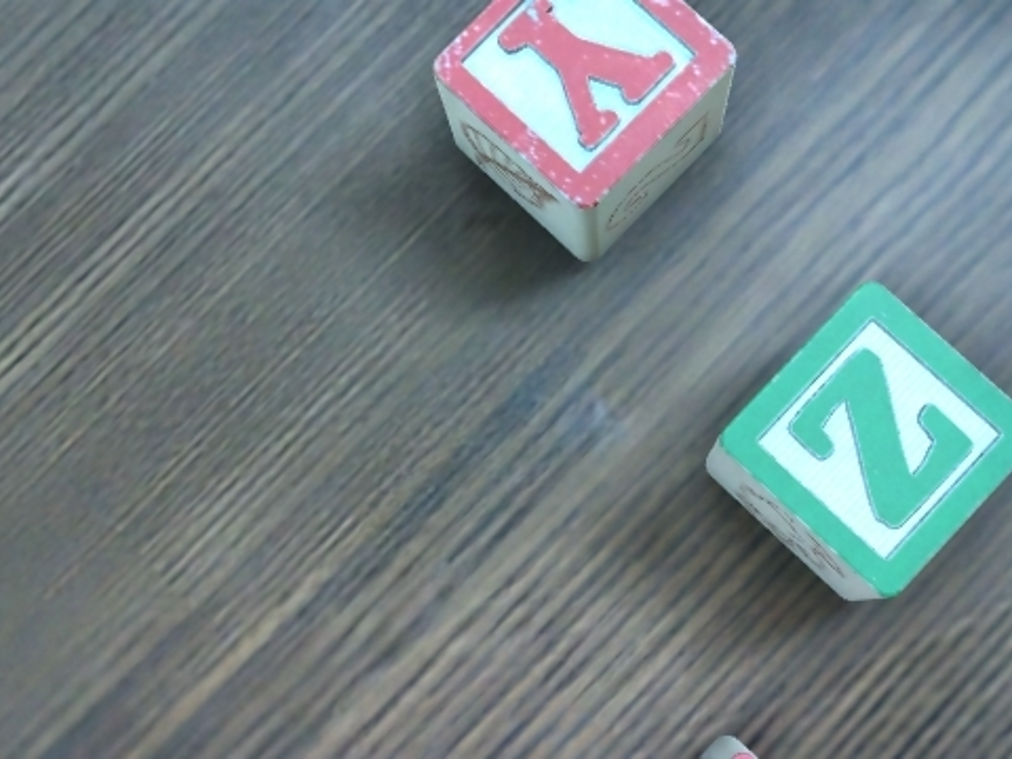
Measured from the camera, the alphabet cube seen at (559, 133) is eight inches away.
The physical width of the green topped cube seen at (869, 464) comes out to one inch.
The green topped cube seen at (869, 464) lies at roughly eight inches from the camera.
